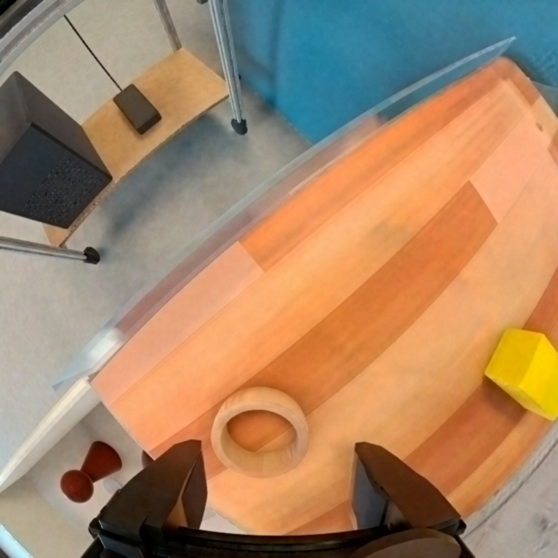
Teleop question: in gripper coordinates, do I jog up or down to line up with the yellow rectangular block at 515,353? Up.
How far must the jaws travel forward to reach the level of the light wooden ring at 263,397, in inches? 0.4 in.
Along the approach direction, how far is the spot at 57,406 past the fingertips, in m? 0.024 m.
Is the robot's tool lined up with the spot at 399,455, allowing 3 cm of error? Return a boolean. False
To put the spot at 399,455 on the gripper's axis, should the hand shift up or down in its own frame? Down.
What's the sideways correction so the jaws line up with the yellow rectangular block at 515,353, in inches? 4.7 in to the right.
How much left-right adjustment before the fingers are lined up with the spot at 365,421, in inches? 1.6 in to the right.
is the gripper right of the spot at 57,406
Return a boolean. True
